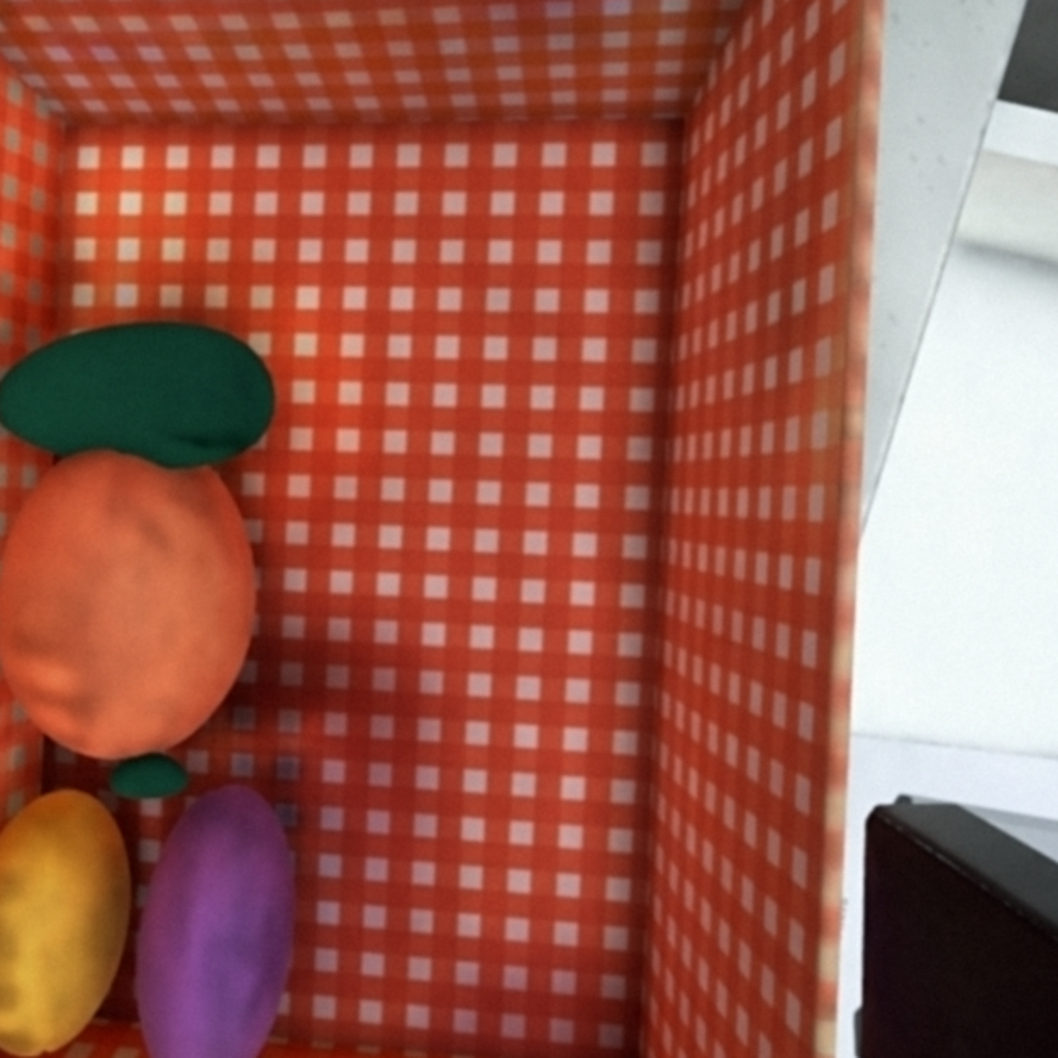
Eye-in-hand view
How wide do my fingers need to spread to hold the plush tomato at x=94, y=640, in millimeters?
roughly 51 mm

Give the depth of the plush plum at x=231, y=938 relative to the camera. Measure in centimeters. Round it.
It's about 24 cm away.

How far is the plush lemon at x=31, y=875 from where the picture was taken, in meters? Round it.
Its depth is about 0.25 m.

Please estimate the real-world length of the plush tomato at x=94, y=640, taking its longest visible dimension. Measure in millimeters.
I'd guess 97 mm.

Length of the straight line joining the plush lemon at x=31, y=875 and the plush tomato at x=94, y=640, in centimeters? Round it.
About 5 cm apart.

